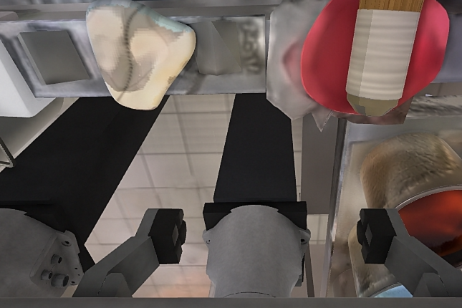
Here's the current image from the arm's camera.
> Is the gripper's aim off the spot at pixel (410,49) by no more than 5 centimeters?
No
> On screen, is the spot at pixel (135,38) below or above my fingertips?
The spot at pixel (135,38) appears above the fingertips in the image.
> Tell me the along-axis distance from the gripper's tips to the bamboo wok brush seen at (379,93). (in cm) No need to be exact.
About 15 centimeters.
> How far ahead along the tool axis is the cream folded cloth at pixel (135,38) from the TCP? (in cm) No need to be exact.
Approx. 18 centimeters.
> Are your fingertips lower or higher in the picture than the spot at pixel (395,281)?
The fingertips are higher in the picture.
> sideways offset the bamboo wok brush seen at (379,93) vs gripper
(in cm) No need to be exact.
That's 9 centimeters right.
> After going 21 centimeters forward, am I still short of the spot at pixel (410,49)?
No
